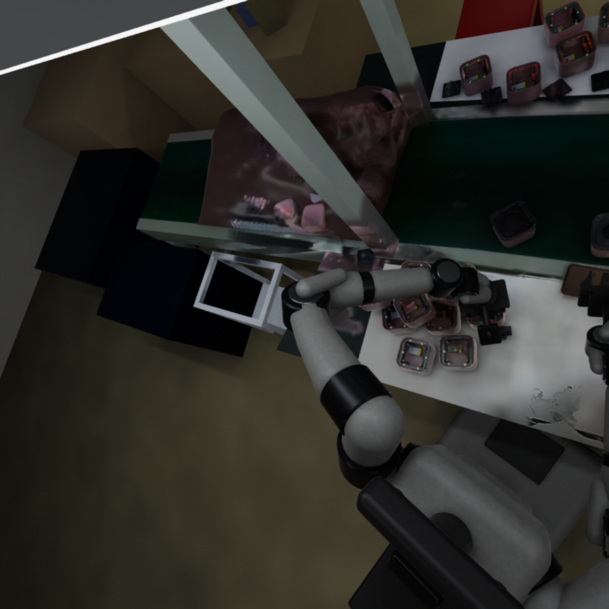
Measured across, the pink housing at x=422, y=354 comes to 9.2 cm.
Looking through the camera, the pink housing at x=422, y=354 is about 109.2 cm away.
